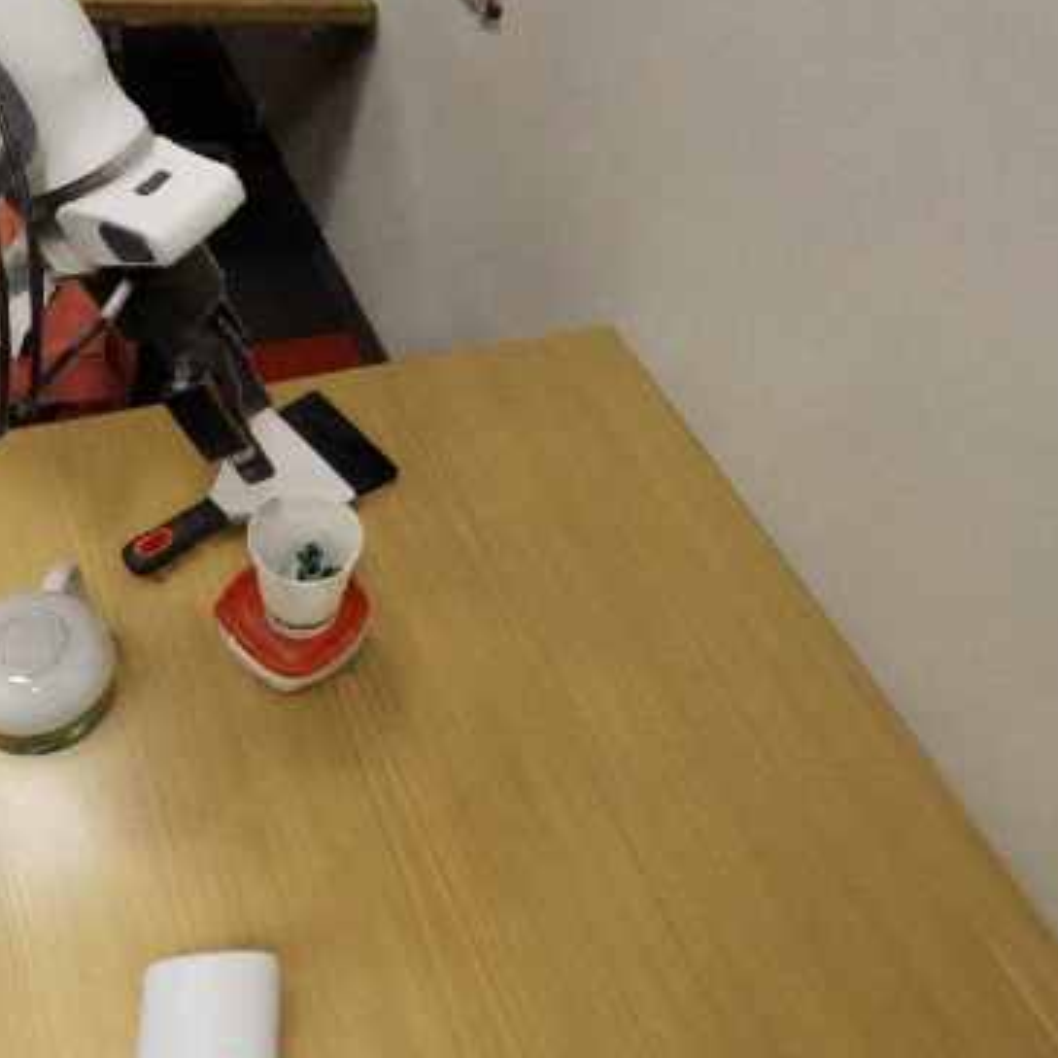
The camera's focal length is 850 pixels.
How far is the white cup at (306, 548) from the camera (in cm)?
71.5
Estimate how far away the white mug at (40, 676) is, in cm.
68.5
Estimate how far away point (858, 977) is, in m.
0.73
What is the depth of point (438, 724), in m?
0.79
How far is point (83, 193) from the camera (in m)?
0.44
